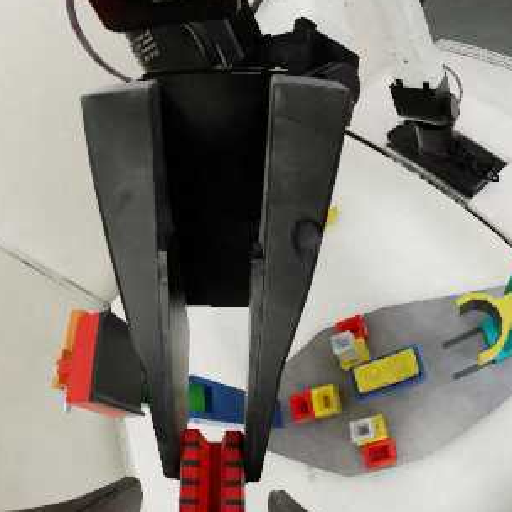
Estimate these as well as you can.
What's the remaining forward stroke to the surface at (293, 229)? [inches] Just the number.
0.5
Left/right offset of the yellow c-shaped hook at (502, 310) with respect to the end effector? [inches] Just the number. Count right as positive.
9.2
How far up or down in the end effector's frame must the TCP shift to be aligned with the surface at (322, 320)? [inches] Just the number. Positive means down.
3.3
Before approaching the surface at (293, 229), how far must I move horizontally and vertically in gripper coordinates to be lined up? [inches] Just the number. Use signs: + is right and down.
[1.1, -3.7]
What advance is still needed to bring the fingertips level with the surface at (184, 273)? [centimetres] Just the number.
5.5
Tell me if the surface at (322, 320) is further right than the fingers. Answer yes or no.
yes
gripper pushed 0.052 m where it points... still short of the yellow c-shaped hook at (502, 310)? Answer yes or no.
yes
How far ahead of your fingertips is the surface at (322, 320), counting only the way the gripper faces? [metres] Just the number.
0.306
